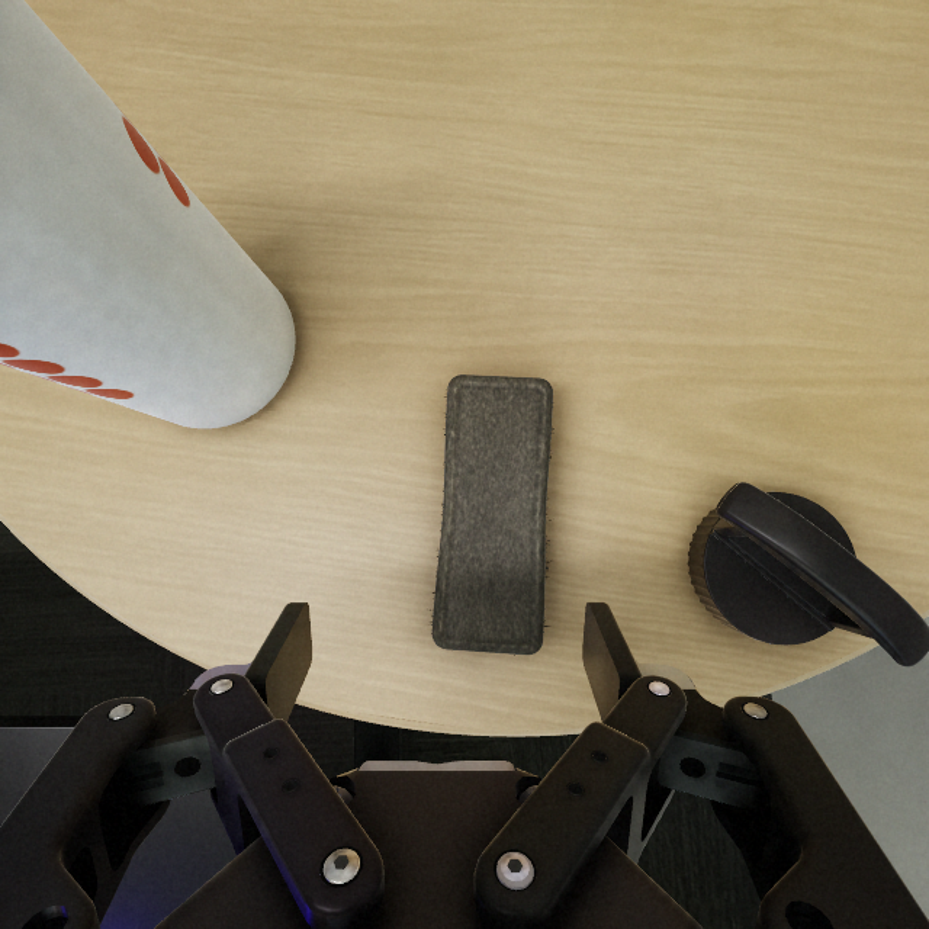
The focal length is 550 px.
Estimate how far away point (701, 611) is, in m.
0.27
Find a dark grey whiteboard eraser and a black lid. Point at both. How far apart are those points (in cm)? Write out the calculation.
Dark grey whiteboard eraser: at (513, 447), depth ~ 25.3 cm
Black lid: at (800, 581), depth ~ 24.4 cm
Offset across the image ~ 13.9 cm
Depth offset = 25.3 - 24.4 = 0.9 cm
Straight-line distance = sqrt(offset across the image**2 + depth offset**2) = sqrt(13.9**2 + 0.9**2) = 13.9 cm
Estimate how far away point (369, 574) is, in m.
0.28
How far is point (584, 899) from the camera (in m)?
0.08
